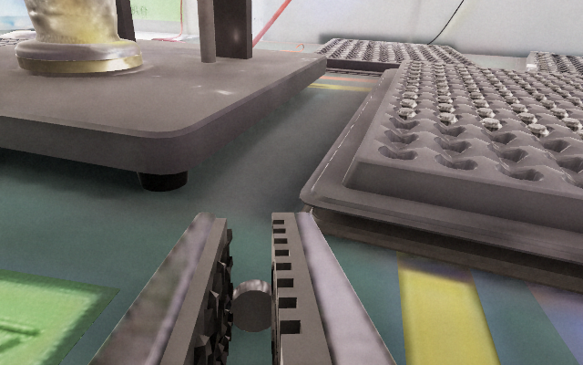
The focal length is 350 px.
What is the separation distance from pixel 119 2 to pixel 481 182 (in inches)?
10.53

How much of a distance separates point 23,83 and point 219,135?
0.098 metres

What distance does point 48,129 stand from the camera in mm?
117

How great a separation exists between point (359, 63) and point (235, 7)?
0.184 m

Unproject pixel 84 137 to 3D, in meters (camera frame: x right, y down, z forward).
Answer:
(-0.067, -0.015, 0.114)

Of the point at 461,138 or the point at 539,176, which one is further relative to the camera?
the point at 461,138

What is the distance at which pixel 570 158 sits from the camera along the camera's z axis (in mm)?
125

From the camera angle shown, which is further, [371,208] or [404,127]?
[404,127]

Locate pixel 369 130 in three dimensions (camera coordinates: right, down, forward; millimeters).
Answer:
(31, -21, 140)

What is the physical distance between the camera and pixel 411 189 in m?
0.109

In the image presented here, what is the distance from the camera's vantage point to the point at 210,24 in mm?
217

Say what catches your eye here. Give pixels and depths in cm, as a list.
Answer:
- tray (513, 172): 11.6 cm

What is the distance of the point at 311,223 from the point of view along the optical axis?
0.199ft

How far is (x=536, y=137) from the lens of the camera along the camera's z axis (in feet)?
0.490

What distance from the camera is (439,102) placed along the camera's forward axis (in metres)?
0.194

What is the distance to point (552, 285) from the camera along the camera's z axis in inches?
3.76

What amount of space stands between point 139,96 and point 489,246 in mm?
139

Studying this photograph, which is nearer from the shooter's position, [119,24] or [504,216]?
[504,216]
